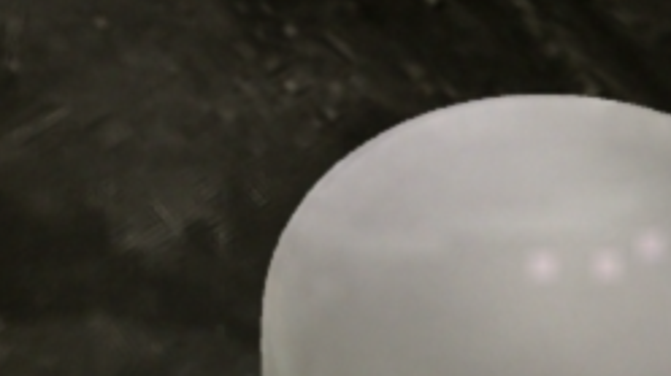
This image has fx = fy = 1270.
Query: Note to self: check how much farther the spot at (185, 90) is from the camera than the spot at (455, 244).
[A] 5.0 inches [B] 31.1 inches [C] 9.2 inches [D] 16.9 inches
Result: A
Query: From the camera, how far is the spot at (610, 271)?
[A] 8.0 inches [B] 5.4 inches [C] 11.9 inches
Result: B
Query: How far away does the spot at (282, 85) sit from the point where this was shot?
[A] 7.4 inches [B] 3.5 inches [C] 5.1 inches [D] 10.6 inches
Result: D
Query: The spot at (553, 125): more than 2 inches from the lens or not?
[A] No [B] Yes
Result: B
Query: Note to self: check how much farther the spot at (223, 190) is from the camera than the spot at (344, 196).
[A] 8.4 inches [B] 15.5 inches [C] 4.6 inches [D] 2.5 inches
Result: C
